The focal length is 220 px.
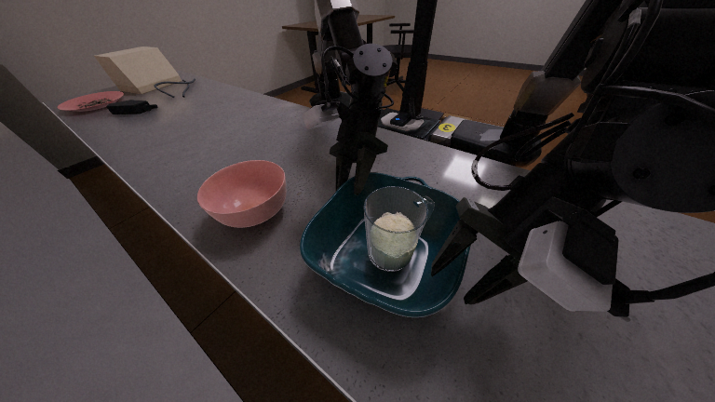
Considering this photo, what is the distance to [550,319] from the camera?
285 millimetres

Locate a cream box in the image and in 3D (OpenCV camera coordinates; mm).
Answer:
[127,73], at (-980, -544, 928)

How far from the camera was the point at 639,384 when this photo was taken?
23.8 centimetres

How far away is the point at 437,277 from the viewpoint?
30.7cm

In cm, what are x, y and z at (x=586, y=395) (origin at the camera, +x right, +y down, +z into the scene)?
(24.3, 20.8, 23.2)

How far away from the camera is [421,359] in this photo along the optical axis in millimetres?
259

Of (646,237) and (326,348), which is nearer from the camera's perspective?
(326,348)

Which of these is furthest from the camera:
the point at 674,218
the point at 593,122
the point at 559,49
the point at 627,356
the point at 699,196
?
the point at 674,218

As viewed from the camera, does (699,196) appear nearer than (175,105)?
Yes

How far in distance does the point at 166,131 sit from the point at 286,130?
0.395 m

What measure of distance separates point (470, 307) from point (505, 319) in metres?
0.042

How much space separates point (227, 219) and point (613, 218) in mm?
681

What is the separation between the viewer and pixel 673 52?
0.476 ft

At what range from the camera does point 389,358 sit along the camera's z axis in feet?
0.854

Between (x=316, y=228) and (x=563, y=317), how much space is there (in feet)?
1.157

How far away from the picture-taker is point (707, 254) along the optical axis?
1.133 ft

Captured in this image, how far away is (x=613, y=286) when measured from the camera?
0.446ft

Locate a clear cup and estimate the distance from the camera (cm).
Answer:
[384, 246], 28.2 cm

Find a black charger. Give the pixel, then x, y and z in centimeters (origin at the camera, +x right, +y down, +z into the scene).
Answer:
[134, 109], at (-81.7, -33.6, 80.0)

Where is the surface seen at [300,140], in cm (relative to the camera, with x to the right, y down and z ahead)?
(-16.9, -17.9, 64.2)

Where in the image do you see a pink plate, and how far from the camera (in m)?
(95, 101), 0.899 m

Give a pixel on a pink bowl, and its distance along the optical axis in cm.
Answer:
(263,192), 46.4 cm
